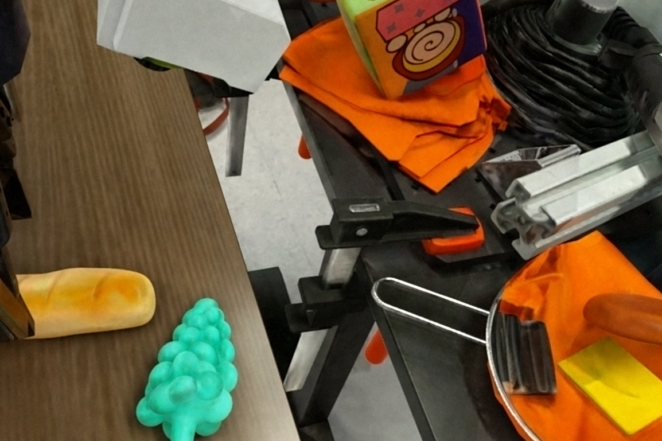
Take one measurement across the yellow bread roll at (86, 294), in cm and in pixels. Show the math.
Physical size: about 3.3 cm
Opposite edges: (83, 267), (91, 332)
Size in pixels = sqrt((91 - 83)^2 + (332 - 267)^2) = 65 px
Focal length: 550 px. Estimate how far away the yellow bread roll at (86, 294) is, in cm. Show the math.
Distance from the camera = focal length * physical size / size in pixels = 550 * 3.3 / 65 = 27.9 cm
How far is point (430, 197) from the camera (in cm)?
37.4
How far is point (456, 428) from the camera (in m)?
0.298
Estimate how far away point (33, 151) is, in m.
0.340
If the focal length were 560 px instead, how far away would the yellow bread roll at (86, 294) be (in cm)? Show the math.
Distance from the camera = focal length * physical size / size in pixels = 560 * 3.3 / 65 = 28.4 cm
